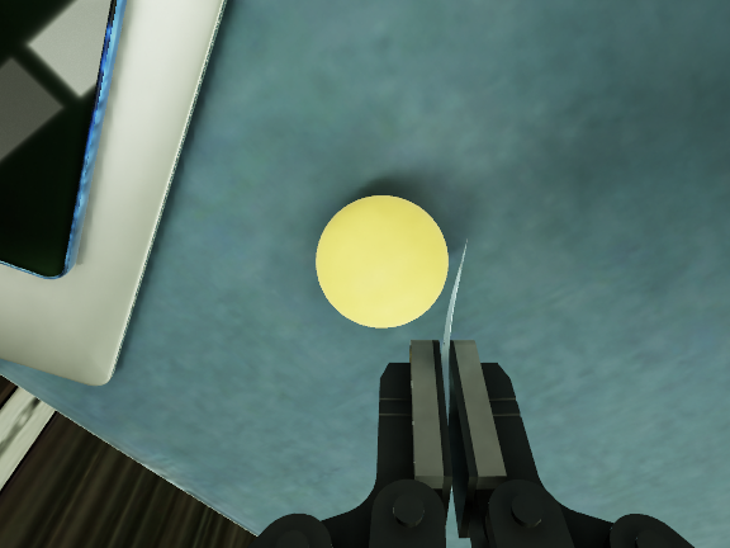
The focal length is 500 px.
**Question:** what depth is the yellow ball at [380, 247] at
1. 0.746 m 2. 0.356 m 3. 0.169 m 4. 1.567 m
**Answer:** 3

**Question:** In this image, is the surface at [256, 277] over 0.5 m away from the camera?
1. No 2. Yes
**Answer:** 1

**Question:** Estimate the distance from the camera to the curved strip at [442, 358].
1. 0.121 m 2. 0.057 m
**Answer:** 1

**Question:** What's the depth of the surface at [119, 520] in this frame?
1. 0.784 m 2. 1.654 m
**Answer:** 1

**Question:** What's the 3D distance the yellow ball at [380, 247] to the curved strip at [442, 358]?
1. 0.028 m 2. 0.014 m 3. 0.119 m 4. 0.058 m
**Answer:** 4

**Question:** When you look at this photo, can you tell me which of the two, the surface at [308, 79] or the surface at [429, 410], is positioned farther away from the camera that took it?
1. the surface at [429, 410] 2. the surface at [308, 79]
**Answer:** 2

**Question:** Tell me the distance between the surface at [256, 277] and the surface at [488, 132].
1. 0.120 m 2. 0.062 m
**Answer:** 1

